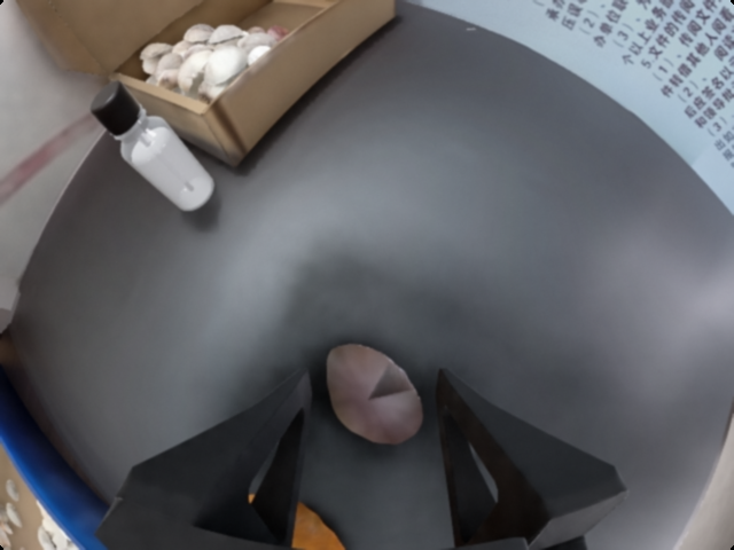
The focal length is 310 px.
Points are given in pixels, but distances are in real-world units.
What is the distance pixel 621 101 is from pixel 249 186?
278mm

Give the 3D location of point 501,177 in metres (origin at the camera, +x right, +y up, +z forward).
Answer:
(0.069, 0.051, 0.146)

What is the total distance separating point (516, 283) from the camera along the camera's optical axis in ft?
0.43

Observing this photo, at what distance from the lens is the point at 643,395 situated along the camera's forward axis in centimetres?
11.4

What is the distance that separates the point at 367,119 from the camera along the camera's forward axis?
157 millimetres

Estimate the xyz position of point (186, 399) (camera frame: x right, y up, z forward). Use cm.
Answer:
(-8.4, -5.8, 12.1)

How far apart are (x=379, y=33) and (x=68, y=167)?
0.842ft

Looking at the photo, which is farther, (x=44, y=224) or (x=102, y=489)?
(x=44, y=224)

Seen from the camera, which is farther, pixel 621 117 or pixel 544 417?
pixel 621 117

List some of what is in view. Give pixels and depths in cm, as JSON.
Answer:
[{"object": "black cylinder", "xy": [106, 108], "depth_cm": 7.1}, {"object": "bottle", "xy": [166, 164], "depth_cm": 10.9}, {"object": "pink seashell", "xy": [360, 397], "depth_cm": 11.3}]

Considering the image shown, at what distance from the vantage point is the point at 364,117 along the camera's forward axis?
15.8 cm

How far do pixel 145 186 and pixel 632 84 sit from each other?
347 mm

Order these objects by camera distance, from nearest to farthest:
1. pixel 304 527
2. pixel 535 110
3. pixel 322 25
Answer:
pixel 304 527 < pixel 322 25 < pixel 535 110

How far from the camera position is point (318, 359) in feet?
0.41

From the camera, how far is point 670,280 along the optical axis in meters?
0.13

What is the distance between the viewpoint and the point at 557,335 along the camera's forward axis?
0.12 meters

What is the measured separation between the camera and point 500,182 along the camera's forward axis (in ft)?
0.48

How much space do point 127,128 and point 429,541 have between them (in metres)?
0.21
